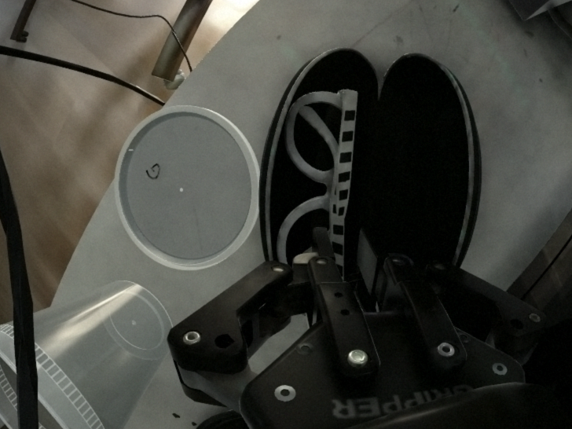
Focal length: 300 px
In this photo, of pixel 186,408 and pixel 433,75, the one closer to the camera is pixel 433,75.
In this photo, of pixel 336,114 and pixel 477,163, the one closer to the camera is pixel 477,163.
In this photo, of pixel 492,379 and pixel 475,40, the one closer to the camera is pixel 492,379.
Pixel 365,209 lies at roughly 18.0 centimeters from the camera.
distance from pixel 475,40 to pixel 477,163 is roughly 12.8 centimeters
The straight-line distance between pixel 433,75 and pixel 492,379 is 15.4 centimeters.
